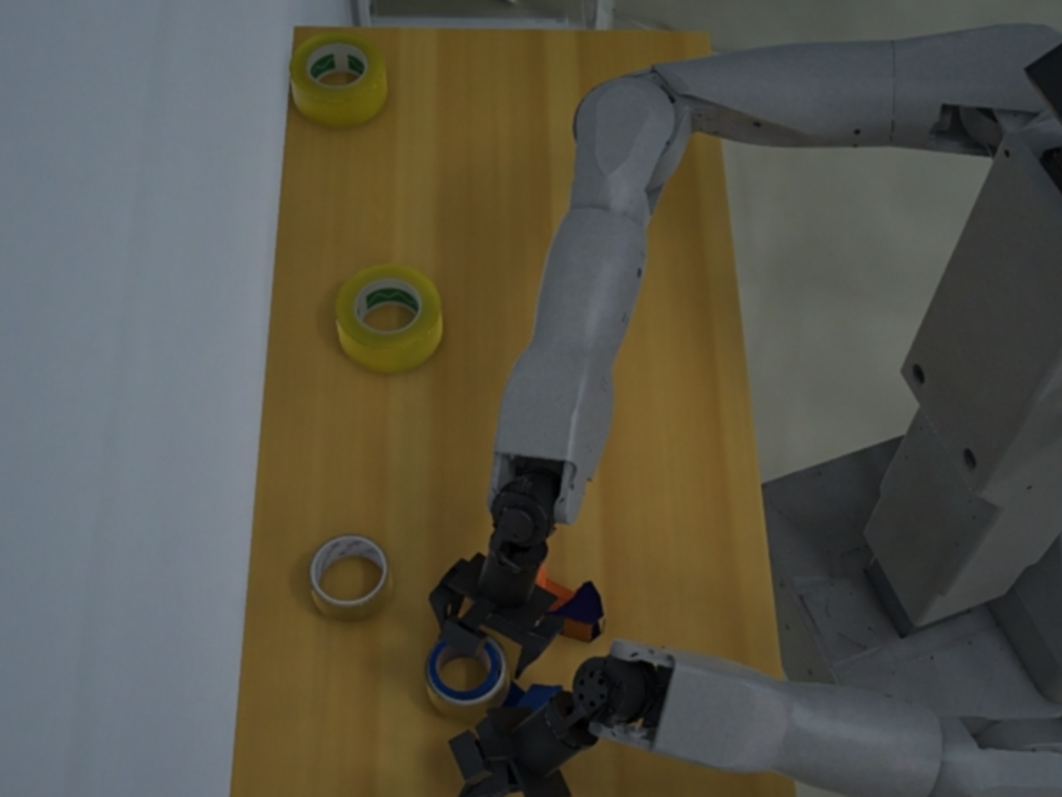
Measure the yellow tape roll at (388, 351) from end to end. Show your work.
True span ~ 13.9 cm
Edge pixels: (388, 263), (388, 371)
Span in the image = 371 - 263 = 108 px
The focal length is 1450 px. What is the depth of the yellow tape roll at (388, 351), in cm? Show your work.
Distance from the camera = focal length * true span / span in the image = 1450 * 13.9 / 108 = 186.6 cm
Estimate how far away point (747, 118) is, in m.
1.58
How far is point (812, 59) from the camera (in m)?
1.55
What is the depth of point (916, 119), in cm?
153.6
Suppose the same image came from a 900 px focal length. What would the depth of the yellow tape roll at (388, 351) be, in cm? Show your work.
Distance from the camera = focal length * true span / span in the image = 900 * 13.9 / 108 = 115.8 cm
